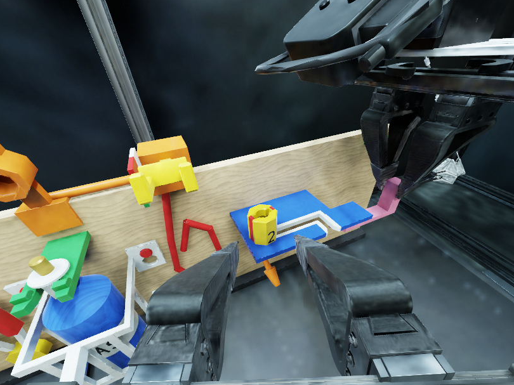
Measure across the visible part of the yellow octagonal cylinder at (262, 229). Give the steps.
Actual size ≈ 3.5 cm
Opposite edges: (262, 204), (262, 244)
Size in pixels = 244 - 204 = 40 px
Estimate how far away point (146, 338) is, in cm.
6.7
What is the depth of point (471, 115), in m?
0.127
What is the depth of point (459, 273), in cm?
28.4
